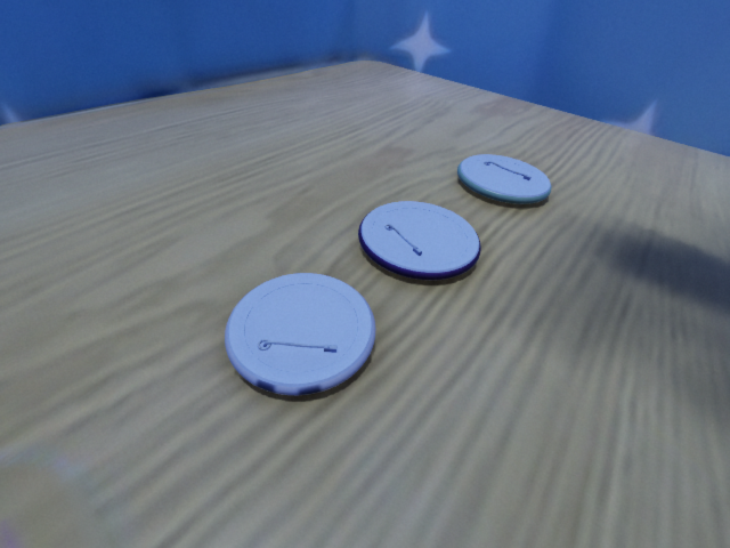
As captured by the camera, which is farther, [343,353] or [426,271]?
[426,271]

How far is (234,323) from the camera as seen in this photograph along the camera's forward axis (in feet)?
0.34

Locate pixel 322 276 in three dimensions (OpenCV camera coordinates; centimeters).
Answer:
(-1.4, 0.1, 12.1)

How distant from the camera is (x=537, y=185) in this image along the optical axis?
0.19m

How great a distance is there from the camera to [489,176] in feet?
0.63

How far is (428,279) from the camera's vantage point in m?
0.13

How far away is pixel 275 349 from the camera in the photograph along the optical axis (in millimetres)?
100

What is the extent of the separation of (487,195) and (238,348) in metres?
0.14

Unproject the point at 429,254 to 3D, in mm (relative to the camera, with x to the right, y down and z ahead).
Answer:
(25, -8, 138)

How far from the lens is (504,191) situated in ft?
0.58

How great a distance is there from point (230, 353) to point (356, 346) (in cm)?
3.4

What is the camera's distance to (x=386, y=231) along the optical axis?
147mm

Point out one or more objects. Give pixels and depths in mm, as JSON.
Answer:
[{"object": "blue brooch", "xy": [508, 174], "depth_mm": 196}]

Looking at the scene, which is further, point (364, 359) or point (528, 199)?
point (528, 199)

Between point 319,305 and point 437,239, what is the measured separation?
2.33 inches

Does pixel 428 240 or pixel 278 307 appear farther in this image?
pixel 428 240

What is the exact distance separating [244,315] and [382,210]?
7.7 centimetres

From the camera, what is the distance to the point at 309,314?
0.361ft
